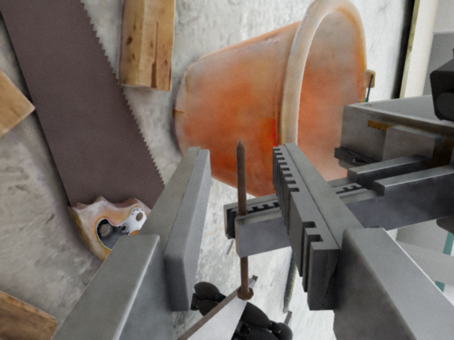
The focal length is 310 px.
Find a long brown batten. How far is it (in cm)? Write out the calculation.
Pixel: (149, 33)
Edges: (118, 42), (173, 45)
Span in the image = sqrt((173 - 118)^2 + (45 - 42)^2) = 55 px
Actual span: about 6.1 cm
Distance from the camera = focal length * actual span / span in the image = 310 * 6.1 / 55 = 34.4 cm
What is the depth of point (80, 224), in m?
0.319
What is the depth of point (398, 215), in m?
0.116
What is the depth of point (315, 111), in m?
0.502
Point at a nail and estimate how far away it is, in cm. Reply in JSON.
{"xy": [240, 159], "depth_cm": 9.5}
